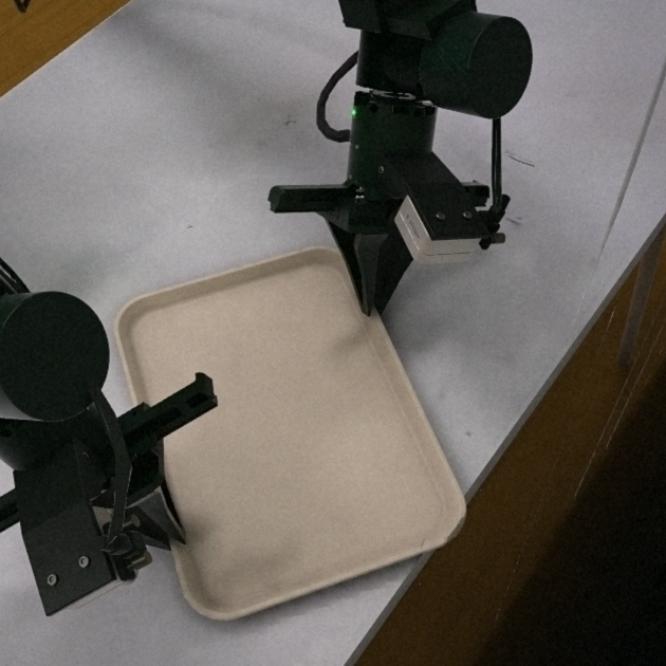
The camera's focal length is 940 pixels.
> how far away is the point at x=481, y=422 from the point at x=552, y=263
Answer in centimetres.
15.3
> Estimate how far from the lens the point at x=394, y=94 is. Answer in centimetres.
63.9
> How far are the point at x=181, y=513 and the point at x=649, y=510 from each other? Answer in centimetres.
97.6
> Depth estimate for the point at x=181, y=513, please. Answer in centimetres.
60.8
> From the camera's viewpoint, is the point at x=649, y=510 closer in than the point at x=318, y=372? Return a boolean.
false
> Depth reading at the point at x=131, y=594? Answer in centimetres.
58.1
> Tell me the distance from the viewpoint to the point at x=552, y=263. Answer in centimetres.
72.1
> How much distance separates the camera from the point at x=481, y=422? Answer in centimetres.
64.4
